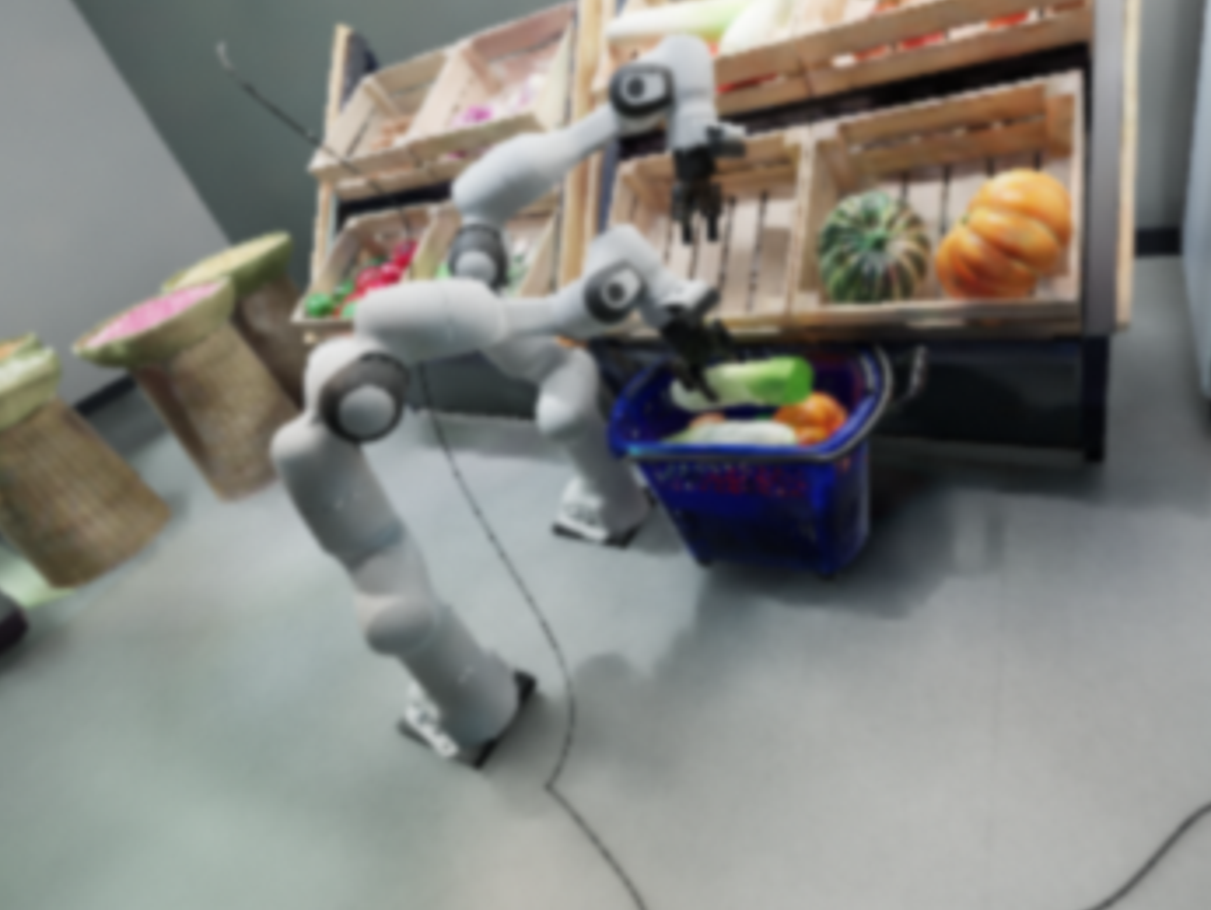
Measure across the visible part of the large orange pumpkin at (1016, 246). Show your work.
Physical size: about 13.8 cm
Opposite edges: (966, 213), (1050, 269)
Apparent size = sqrt((1050 - 966)^2 + (269 - 213)^2) = 101 px
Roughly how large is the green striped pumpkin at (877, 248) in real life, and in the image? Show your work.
Physical size: about 17.7 cm
Opposite edges: (819, 248), (931, 248)
Apparent size = 931 - 819 = 112 px
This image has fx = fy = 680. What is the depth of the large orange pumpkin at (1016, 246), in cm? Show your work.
Depth = focal length * physical size / apparent size = 680 * 13.8 / 101 = 92.9 cm
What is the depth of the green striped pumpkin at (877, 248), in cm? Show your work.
Depth = focal length * physical size / apparent size = 680 * 17.7 / 112 = 107.5 cm
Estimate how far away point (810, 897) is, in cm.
85.1
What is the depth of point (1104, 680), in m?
0.959
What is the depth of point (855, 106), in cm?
123.7
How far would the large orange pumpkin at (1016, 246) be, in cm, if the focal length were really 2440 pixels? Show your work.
Depth = focal length * physical size / apparent size = 2440 * 13.8 / 101 = 333.4 cm
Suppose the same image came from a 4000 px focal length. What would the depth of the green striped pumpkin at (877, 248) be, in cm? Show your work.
Depth = focal length * physical size / apparent size = 4000 * 17.7 / 112 = 632.1 cm
